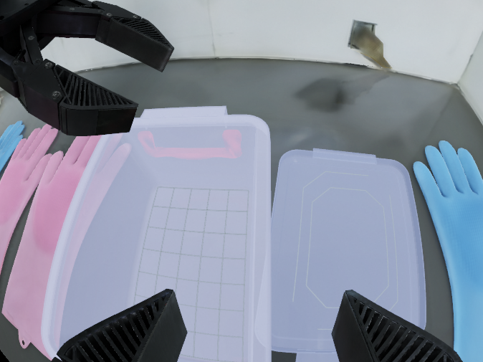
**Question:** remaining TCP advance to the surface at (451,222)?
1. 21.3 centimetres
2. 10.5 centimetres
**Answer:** 2.

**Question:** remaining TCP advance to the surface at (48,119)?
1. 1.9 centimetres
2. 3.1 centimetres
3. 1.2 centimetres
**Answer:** 2.

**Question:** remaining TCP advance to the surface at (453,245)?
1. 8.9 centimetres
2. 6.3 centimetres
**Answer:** 1.

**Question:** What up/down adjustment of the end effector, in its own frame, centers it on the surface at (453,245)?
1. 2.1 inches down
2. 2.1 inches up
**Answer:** 1.

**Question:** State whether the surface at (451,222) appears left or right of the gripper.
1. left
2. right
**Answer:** 2.

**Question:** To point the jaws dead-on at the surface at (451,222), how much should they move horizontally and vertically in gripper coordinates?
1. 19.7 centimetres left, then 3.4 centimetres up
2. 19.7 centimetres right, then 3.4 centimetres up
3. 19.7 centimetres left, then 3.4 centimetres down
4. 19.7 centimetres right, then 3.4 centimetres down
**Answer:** 4.

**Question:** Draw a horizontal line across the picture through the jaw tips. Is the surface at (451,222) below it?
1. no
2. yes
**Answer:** 1.

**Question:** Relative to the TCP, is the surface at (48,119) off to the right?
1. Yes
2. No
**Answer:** 2.

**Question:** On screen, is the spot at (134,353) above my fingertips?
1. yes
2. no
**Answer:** 2.

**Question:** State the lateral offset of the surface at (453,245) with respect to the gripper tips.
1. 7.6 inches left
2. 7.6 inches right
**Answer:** 2.

